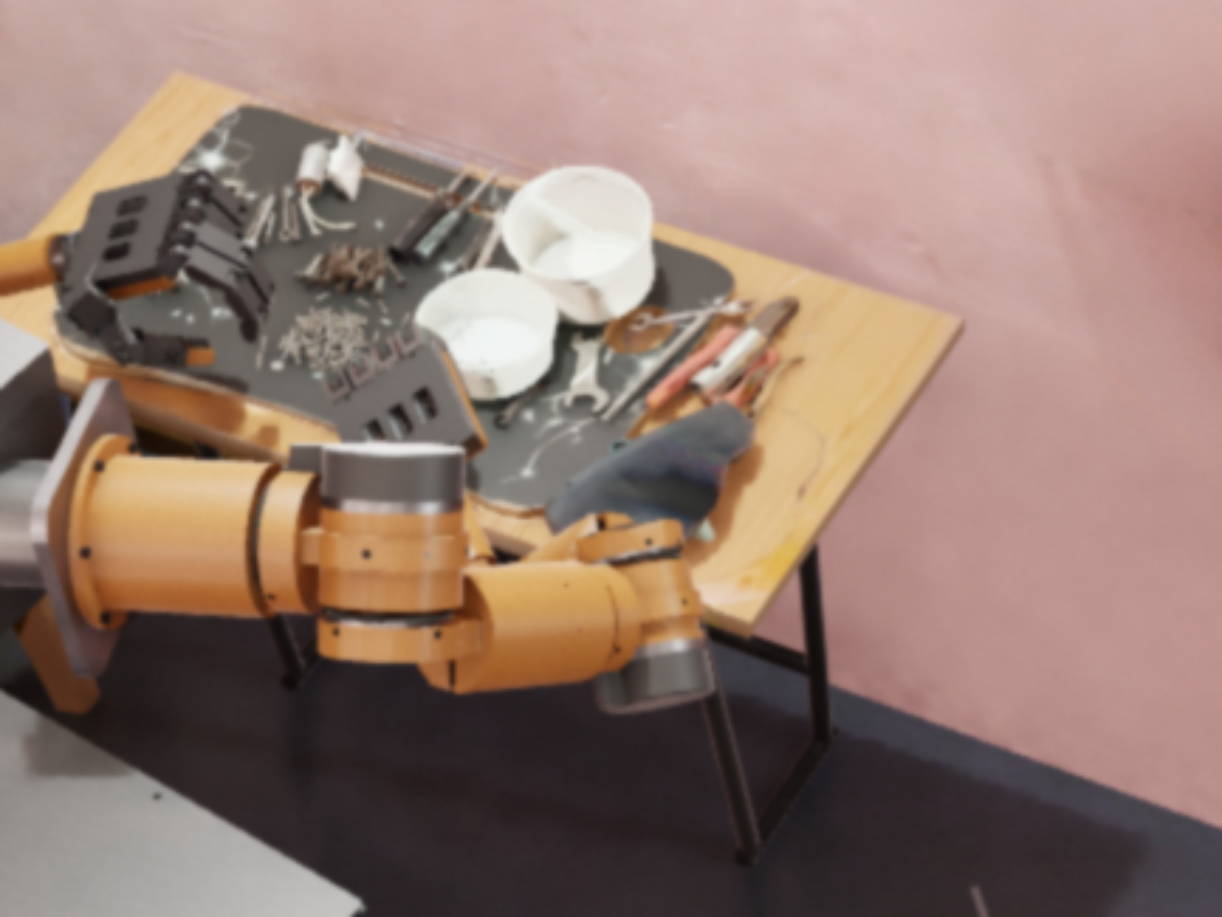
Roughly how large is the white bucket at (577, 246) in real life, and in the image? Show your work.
Actual size ≈ 16.7 cm
Opposite edges: (574, 166), (582, 323)
Size in pixels = sqrt((582 - 574)^2 + (323 - 166)^2) = 157 px
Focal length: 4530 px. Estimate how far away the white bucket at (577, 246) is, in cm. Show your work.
Distance from the camera = focal length * actual size / size in pixels = 4530 * 16.7 / 157 = 481.9 cm
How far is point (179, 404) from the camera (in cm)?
462.2
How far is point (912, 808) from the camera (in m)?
5.127
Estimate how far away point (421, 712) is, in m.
5.289
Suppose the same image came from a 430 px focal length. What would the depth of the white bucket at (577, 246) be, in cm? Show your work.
Distance from the camera = focal length * actual size / size in pixels = 430 * 16.7 / 157 = 45.7 cm
